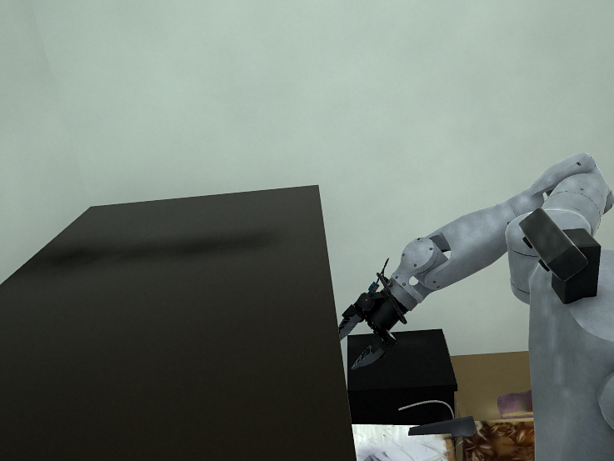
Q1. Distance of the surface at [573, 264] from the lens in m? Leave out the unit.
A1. 0.568

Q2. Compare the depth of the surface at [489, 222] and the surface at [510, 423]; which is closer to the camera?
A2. surface at [489, 222]

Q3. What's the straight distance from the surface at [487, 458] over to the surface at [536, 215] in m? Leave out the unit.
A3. 0.861

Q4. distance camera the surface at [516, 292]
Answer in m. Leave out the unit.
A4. 0.849

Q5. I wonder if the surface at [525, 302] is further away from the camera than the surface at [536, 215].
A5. Yes

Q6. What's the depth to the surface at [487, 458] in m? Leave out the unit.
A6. 1.298

